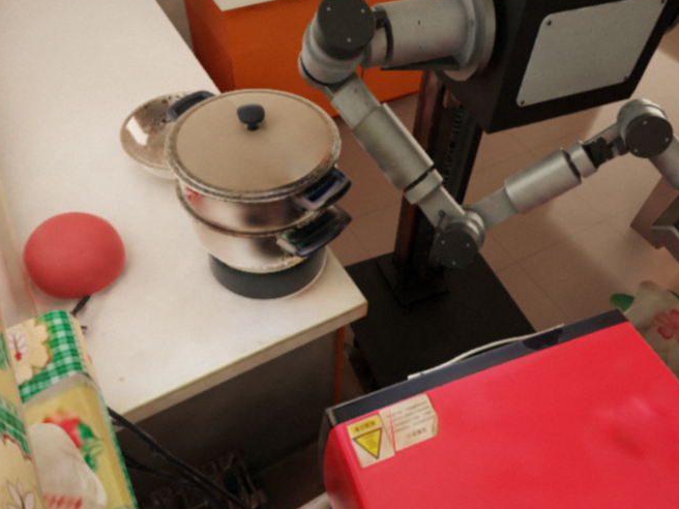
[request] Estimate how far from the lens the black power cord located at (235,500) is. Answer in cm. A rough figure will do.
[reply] 88 cm
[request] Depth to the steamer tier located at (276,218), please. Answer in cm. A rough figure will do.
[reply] 92 cm
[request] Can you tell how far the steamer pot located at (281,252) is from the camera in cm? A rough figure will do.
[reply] 99 cm
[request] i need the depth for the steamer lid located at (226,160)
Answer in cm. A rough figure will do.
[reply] 89 cm
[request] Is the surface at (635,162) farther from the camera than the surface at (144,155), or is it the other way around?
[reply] The surface at (635,162)
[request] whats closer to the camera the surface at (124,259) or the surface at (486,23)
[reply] The surface at (486,23)
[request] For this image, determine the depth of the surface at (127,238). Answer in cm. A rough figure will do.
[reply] 121 cm
